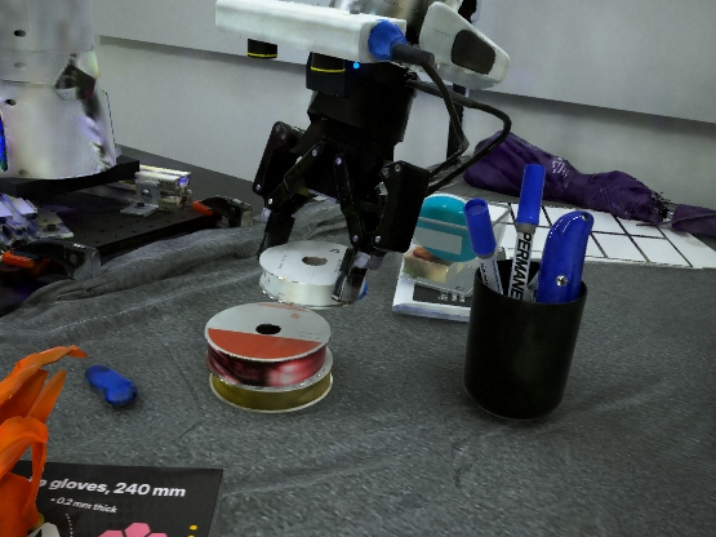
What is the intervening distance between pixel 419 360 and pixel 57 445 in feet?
0.982

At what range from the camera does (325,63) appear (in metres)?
0.413

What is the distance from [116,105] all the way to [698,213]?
152.7 centimetres

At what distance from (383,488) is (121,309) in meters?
0.339

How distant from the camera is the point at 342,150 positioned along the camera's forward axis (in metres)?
0.493

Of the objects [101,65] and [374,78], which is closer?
[374,78]

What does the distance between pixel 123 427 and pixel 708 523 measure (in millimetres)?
397

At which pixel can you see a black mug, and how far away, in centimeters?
[538, 359], 50.4 centimeters

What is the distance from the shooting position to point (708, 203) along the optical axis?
111.2cm

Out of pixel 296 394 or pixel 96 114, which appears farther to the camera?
pixel 96 114

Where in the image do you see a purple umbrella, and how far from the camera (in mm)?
[561,177], 1094 mm

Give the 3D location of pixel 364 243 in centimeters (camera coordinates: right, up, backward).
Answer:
(0.4, 1.7, -47.3)

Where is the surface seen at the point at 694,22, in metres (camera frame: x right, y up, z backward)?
(0.492, 0.360, -1.036)

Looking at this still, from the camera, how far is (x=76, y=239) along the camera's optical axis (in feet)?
2.579

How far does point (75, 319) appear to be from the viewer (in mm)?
640

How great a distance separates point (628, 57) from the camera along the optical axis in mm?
1101

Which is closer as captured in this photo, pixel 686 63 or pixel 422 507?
pixel 422 507

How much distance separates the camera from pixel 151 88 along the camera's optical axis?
1.817 m

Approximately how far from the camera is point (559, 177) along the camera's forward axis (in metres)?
1.095
